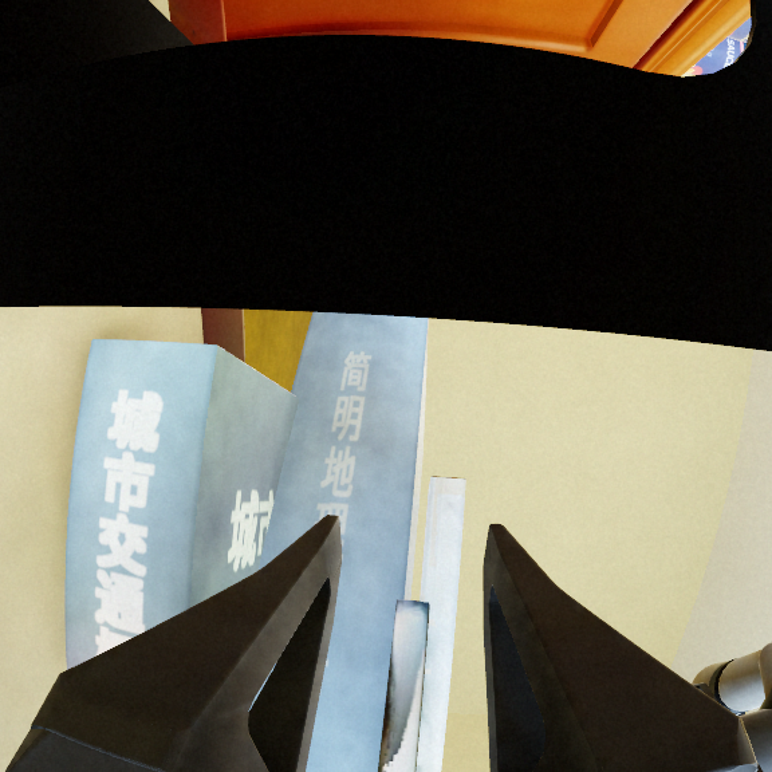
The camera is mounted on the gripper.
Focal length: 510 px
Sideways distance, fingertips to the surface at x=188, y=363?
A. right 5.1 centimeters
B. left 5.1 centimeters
B
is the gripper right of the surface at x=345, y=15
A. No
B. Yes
B
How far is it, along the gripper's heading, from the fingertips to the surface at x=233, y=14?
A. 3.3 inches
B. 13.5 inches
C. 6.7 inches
B
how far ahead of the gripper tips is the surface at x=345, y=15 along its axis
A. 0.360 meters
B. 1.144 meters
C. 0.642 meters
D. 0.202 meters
A
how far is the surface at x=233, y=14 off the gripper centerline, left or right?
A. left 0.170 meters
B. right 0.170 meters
A
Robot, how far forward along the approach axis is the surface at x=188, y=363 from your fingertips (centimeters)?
0.7 centimeters
